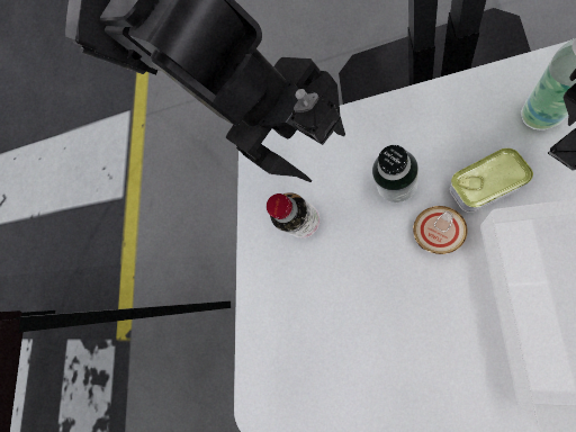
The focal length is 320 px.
1. What's the z-distance of the red capped bottle located at [302, 209] from the camera in inches?
19.9 in.
2. Distance, the dark bottle located at [405, 180] to the red capped bottle located at [302, 209] in inches?
6.3 in.
3. Determine whether pixel [198, 209] is positioned at a distance of less than 36 in from the camera.
No.
4. Estimate the extra distance from the camera to the dark bottle located at [405, 180] compared with pixel [204, 69]. Use inches.
8.2 in.
5. how far pixel [204, 69] from the yellow topped tin can located at [502, 167]
Use inches.
17.2 in.
6. From where this photo was taken, how far away is the yellow topped tin can located at [502, 167] in inches?
18.1 in.
7. Is pixel [358, 201] nearer to the camera than pixel [149, 335], or the other way round?
Pixel [358, 201].
8. Pixel [422, 78] vs pixel [138, 302]: is the first one farther from the camera?
No.
